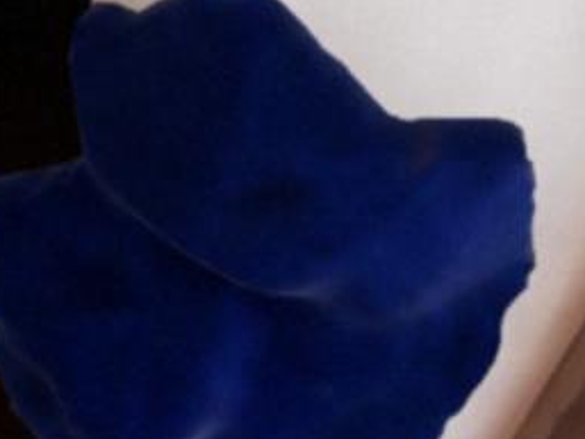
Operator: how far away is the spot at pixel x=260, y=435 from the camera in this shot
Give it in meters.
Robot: 0.190
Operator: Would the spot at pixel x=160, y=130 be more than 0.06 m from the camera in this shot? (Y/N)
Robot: Y
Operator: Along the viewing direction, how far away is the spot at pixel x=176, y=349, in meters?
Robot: 0.163
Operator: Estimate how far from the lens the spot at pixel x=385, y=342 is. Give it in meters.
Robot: 0.170
